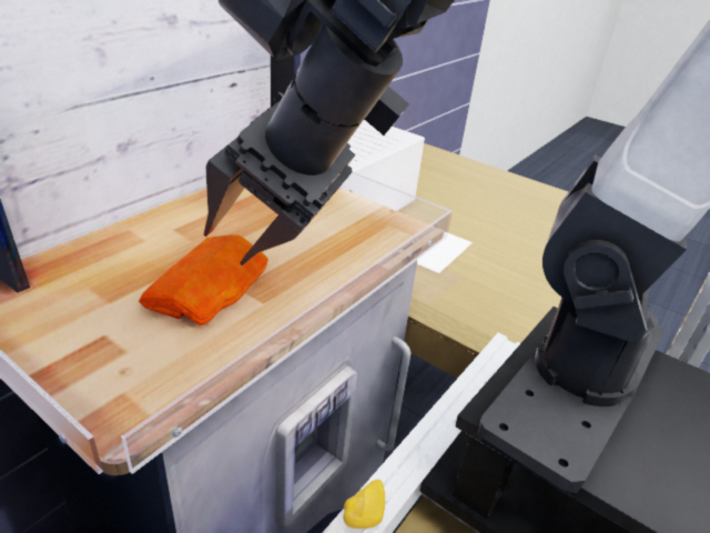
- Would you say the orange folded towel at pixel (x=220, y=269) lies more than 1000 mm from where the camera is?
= no
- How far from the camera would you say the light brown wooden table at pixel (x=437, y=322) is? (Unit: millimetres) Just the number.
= 709
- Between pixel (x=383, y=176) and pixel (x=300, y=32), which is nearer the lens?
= pixel (x=300, y=32)
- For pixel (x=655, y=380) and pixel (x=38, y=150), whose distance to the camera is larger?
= pixel (x=38, y=150)
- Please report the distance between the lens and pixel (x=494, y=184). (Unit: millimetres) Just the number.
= 1089
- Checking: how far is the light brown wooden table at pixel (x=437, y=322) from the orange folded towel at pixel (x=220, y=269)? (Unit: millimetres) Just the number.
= 325
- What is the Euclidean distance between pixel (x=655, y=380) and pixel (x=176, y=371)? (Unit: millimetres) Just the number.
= 362
